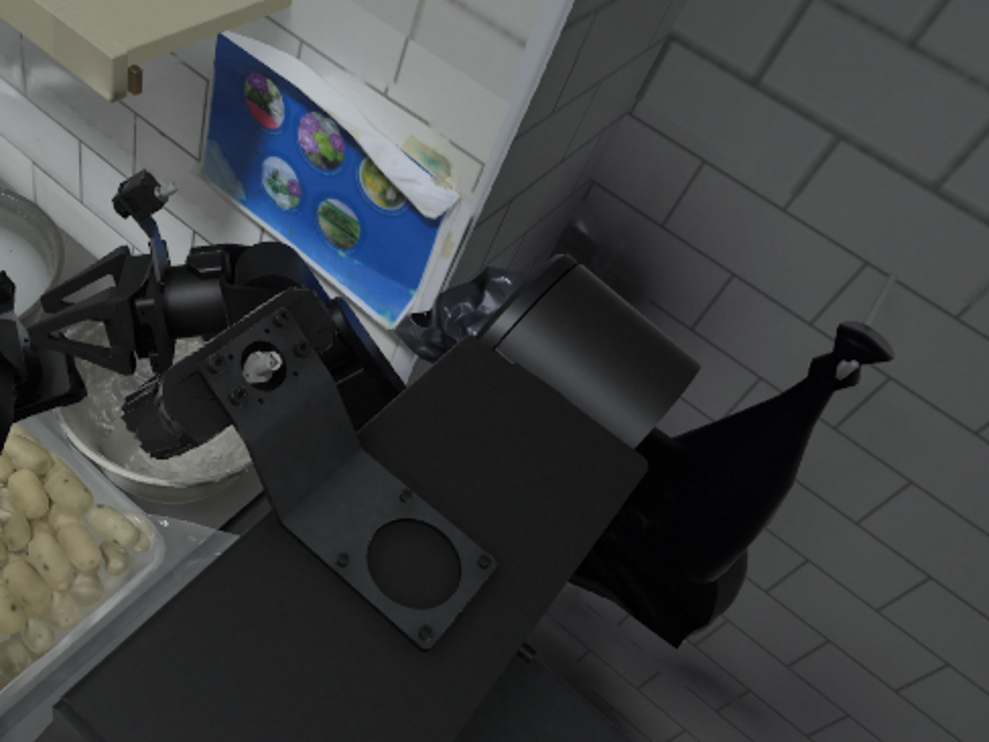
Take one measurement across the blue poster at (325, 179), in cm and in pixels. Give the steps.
Real size ~ 28.5 cm
Opposite edges: (211, 83), (428, 266)
Size in the image = sqrt((428 - 211)**2 + (266 - 83)**2) = 284 px
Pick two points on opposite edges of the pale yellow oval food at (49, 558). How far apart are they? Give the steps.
Real size ~ 5.3 cm
Opposite edges: (31, 540), (68, 578)
Size in the image = sqrt((68 - 31)**2 + (578 - 540)**2) = 53 px
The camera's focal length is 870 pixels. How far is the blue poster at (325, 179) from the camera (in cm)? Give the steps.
Depth = focal length * real size / size in the image = 870 * 28.5 / 284 = 87.3 cm
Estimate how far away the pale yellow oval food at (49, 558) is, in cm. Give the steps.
Depth = focal length * real size / size in the image = 870 * 5.3 / 53 = 87.0 cm
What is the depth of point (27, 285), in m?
1.020
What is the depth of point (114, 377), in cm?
101.9
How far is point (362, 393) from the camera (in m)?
0.714
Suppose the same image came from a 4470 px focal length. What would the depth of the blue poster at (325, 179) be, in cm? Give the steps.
Depth = focal length * real size / size in the image = 4470 * 28.5 / 284 = 448.6 cm
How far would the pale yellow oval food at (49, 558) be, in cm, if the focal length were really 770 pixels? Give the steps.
Depth = focal length * real size / size in the image = 770 * 5.3 / 53 = 77.0 cm
